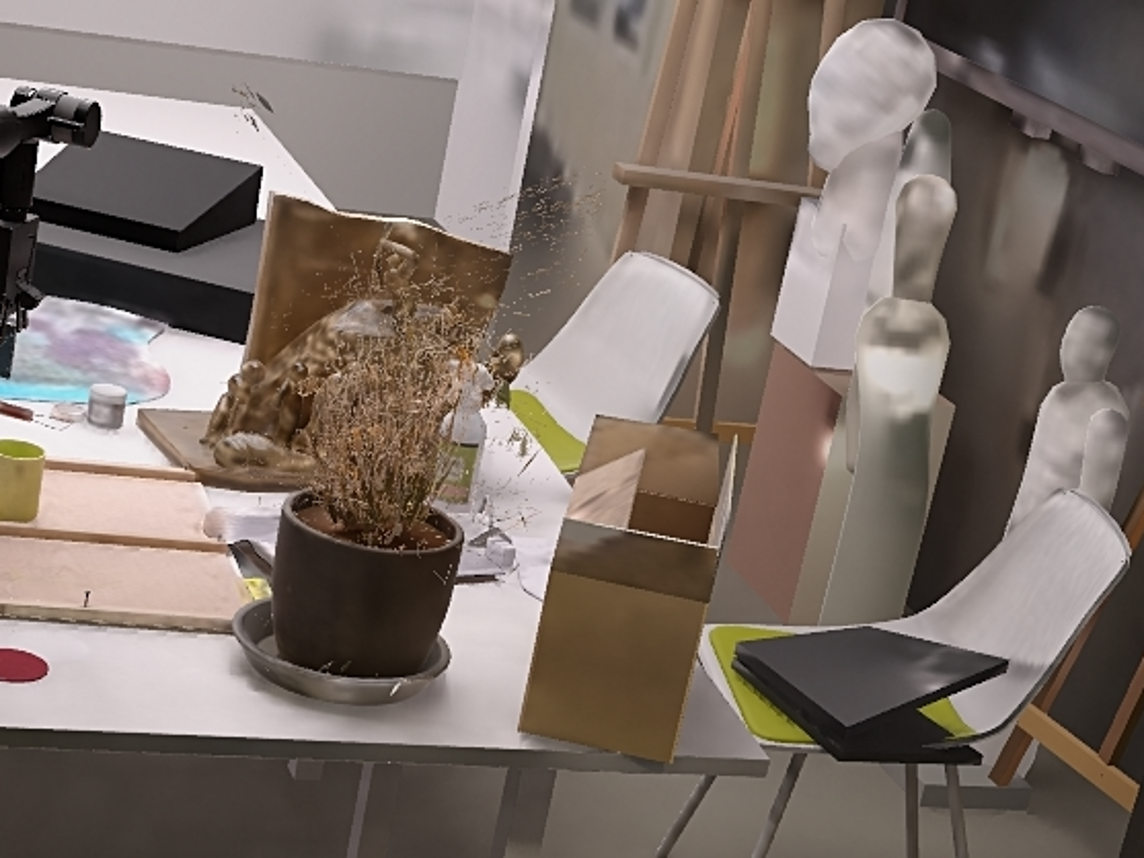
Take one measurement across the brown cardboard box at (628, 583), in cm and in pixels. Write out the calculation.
Actual span ≈ 19.2 cm
Edge pixels: (550, 566), (708, 602)
Span in pixels = √((708 - 550)² + (602 - 566)²) = 162 px
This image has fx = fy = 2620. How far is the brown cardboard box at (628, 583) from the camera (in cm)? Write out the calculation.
Distance = focal length × actual span / span in pixels = 2620 × 19.2 / 162 = 310.5 cm
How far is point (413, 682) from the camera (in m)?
3.178
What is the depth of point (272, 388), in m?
3.940
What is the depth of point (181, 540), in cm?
354.4
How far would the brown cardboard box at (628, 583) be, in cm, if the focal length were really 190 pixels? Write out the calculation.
Distance = focal length × actual span / span in pixels = 190 × 19.2 / 162 = 22.5 cm
